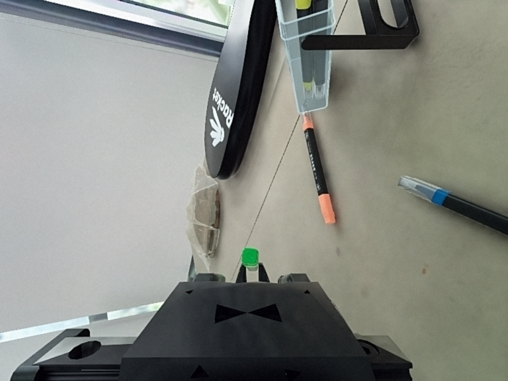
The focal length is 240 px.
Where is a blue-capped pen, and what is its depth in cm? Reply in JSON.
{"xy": [479, 215], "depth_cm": 14.9}
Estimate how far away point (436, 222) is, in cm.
18.2
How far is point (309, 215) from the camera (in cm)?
31.5
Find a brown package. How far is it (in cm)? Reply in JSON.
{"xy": [202, 223], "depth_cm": 62.0}
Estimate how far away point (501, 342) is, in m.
0.149
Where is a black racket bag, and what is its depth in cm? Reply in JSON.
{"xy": [225, 134], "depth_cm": 46.5}
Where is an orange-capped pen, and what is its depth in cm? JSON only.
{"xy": [324, 204], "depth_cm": 27.1}
